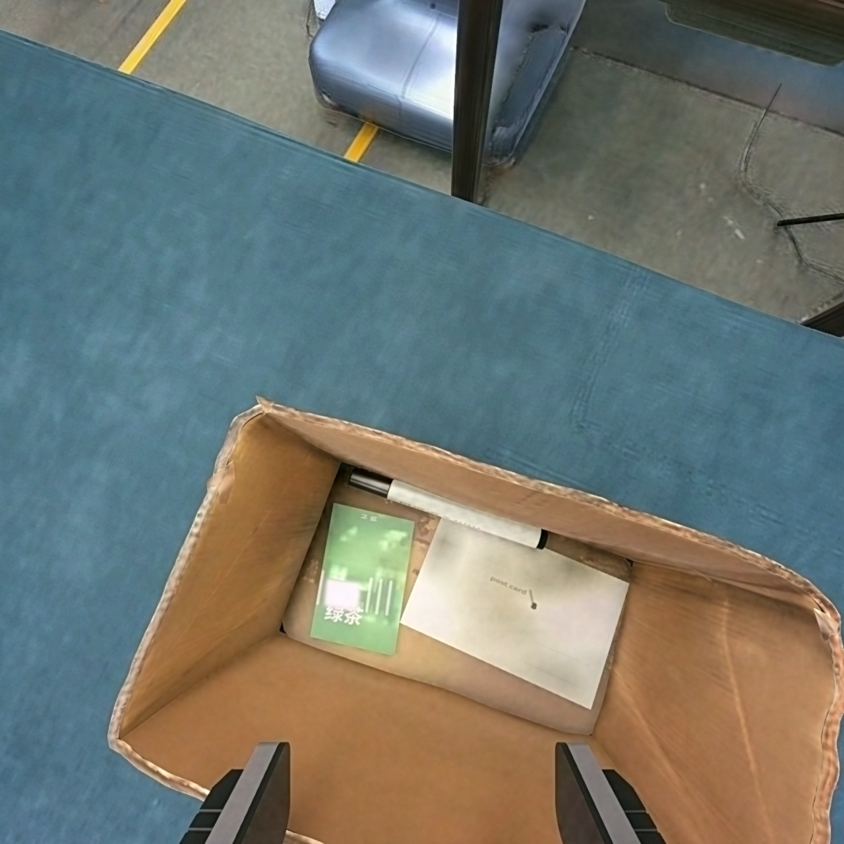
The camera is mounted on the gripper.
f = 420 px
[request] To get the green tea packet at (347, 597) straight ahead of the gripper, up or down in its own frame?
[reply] down
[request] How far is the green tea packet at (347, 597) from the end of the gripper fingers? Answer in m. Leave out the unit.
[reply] 0.202
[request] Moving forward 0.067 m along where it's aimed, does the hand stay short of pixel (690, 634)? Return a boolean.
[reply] true
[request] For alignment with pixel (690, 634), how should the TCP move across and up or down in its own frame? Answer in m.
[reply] 0.139 right, then 0.021 down
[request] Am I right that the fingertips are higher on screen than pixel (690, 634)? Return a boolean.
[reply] false
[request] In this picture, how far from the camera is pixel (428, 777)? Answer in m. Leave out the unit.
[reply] 0.186
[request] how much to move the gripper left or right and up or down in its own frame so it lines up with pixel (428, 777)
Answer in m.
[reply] 0.003 right, then 0.067 down
